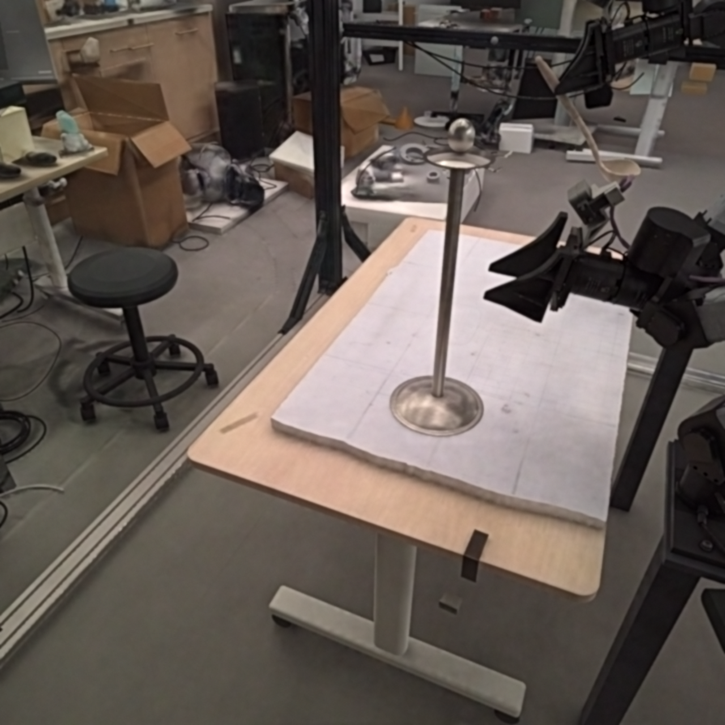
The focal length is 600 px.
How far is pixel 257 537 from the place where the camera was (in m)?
1.537

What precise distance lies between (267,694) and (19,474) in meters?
0.974

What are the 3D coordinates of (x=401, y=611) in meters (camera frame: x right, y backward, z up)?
(0.071, -1.111, -0.458)

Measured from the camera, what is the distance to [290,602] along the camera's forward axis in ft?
4.254

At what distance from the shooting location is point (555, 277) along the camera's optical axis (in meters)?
0.730

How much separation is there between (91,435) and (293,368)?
3.452ft

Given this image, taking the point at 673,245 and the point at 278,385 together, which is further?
the point at 278,385

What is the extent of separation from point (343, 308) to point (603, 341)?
504 mm

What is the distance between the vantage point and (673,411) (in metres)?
1.953

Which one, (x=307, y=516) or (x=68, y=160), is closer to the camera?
(x=307, y=516)

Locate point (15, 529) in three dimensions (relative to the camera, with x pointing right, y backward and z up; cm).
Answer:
(-89.1, -154.8, -42.9)

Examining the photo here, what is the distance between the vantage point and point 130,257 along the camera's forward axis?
1.798 meters

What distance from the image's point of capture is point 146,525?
1563 millimetres

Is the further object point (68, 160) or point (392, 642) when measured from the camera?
point (68, 160)

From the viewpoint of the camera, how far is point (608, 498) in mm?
811

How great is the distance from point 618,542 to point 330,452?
998 mm

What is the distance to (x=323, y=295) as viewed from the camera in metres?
2.448
